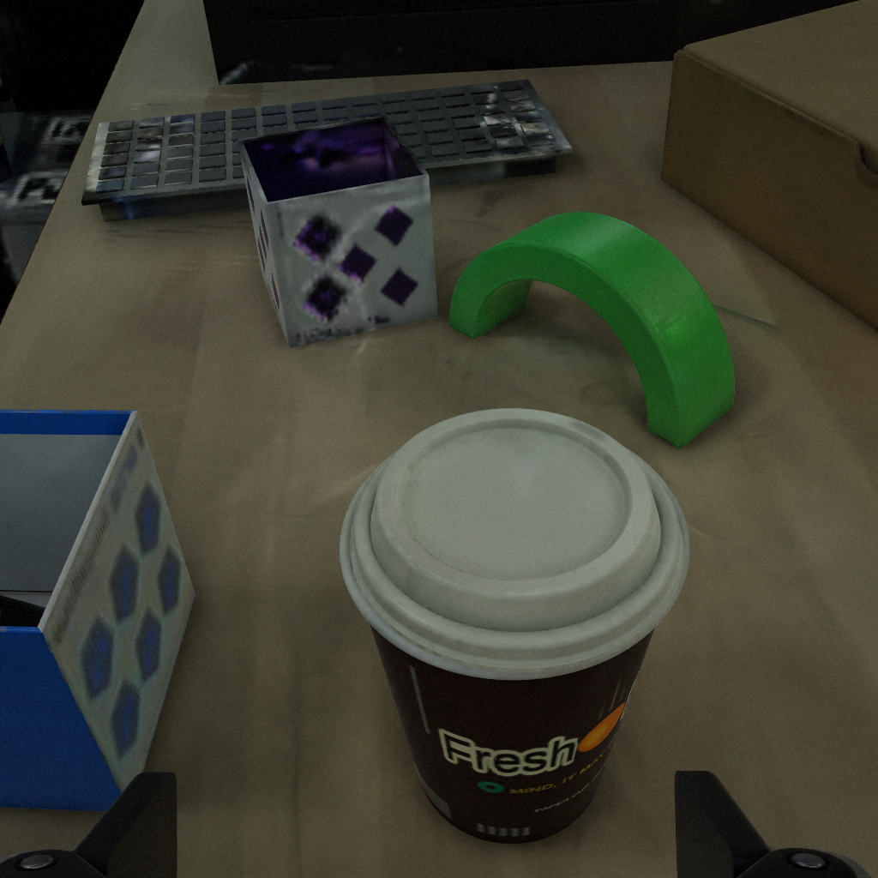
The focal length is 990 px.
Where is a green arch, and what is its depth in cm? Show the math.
Location: (673, 355)
Endpoints: (489, 248), (734, 378)
Apparent size = √((734 − 489)² + (378 − 248)²) = 277 px
Physical size ≈ 12.5 cm
Distance = focal length × physical size ÷ apparent size = 990 × 12.5 ÷ 277 = 44.7 cm
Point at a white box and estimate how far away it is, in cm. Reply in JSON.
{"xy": [344, 217], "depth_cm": 47.3}
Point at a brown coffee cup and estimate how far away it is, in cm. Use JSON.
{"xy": [490, 753], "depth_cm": 25.7}
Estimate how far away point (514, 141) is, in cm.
62.7
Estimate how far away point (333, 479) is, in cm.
42.9
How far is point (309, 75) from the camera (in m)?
0.776
